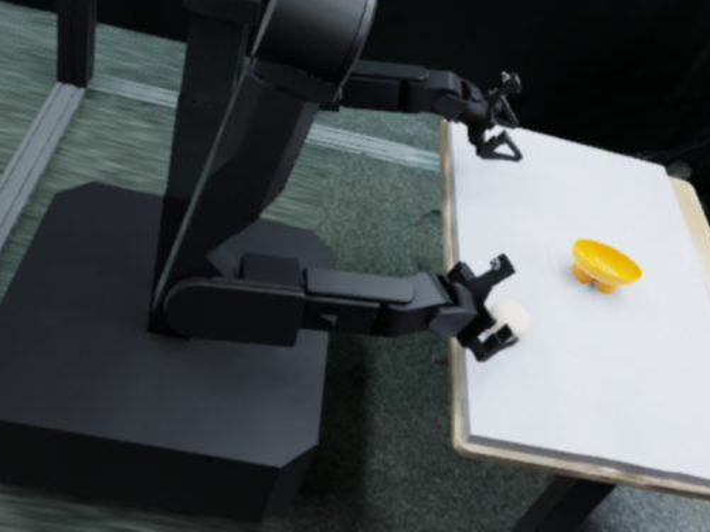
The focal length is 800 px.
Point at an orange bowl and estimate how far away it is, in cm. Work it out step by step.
Location: (588, 268)
Endpoints: (572, 253), (634, 282)
Size in the image = sqrt((634 - 572)**2 + (282 - 253)**2) = 68 px
Actual size ~ 11.7 cm
Distance from the camera = focal length * actual size / size in the image = 800 * 11.7 / 68 = 137.6 cm
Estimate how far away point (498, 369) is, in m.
1.222
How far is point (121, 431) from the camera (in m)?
1.338
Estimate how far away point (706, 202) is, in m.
2.596
